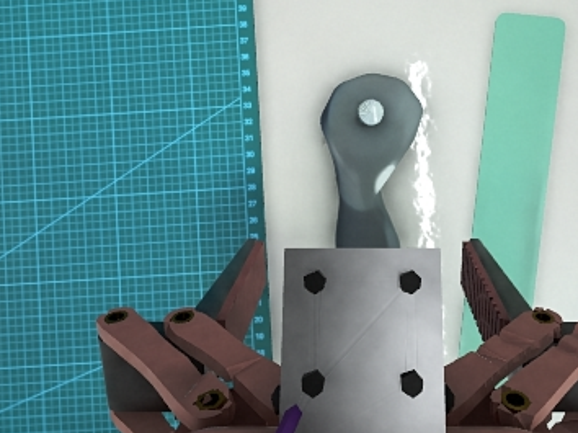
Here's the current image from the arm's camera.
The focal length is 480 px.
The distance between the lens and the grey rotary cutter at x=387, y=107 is 0.27 meters.
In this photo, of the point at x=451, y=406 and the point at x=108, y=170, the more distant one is the point at x=108, y=170.
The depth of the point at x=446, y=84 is 0.28 meters.
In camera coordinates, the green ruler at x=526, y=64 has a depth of 0.27 meters.
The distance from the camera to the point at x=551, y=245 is 0.28 meters.
